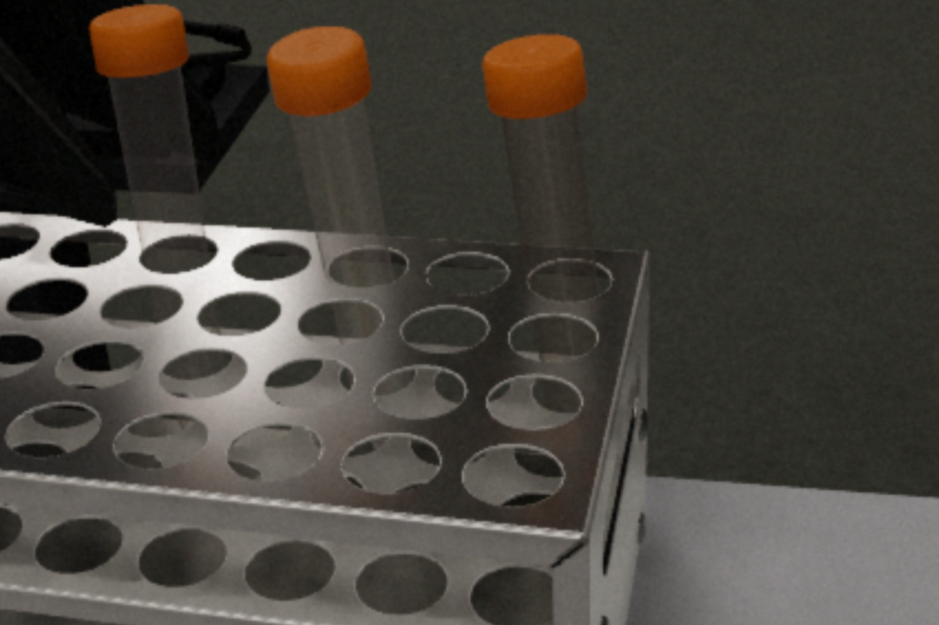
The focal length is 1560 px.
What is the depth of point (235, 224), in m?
1.928
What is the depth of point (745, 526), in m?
0.386
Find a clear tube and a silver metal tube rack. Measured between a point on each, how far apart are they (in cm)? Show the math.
Clear tube: pixel (146, 144), depth ~ 35.2 cm
Silver metal tube rack: pixel (484, 608), depth ~ 34.5 cm
Gap in the image plane ~ 12.8 cm
Depth gap = 35.2 - 34.5 = 0.7 cm
Distance = sqrt(gap in the image plane**2 + depth gap**2) = sqrt(12.8**2 + 0.7**2) = 12.8 cm
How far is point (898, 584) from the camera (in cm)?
36.4
